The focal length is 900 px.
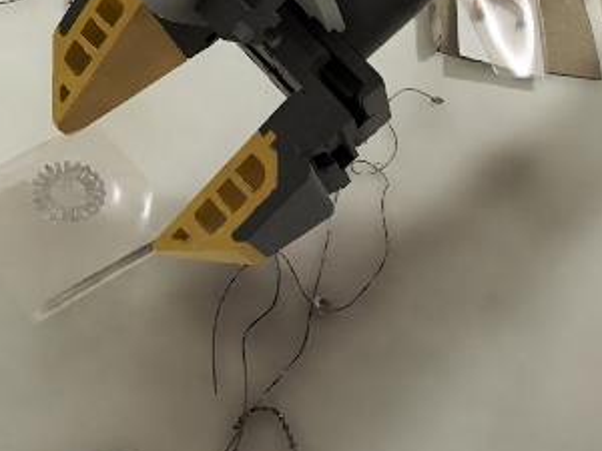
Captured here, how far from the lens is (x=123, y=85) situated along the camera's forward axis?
0.357 m

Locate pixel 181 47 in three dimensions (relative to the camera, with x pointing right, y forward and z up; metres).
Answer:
(-0.049, 0.368, 0.074)

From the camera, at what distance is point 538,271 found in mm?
428

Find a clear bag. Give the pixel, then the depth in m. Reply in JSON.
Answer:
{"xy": [63, 197], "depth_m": 0.331}

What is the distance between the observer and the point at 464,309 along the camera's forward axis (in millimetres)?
410

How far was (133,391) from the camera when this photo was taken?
14.25 inches

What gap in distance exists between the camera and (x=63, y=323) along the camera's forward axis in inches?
14.60

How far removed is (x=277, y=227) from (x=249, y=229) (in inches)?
0.59

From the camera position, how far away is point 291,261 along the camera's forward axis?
1.332 feet

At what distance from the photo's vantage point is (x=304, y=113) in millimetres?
300

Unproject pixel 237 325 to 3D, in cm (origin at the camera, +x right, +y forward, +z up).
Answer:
(-2.7, 38.5, -4.3)

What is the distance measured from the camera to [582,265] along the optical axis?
43.5 cm
